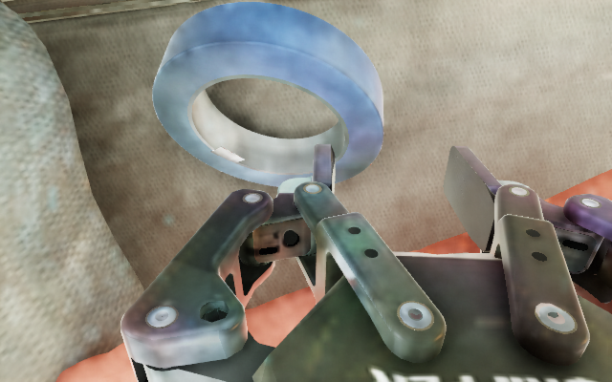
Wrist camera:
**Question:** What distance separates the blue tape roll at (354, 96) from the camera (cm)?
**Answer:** 15.7

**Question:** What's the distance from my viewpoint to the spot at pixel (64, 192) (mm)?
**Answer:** 170

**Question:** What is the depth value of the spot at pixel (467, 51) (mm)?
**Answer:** 245

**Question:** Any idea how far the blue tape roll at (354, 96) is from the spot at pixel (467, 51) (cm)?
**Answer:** 13.0

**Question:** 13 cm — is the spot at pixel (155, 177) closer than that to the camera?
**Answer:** No

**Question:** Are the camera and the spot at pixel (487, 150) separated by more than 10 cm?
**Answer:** Yes

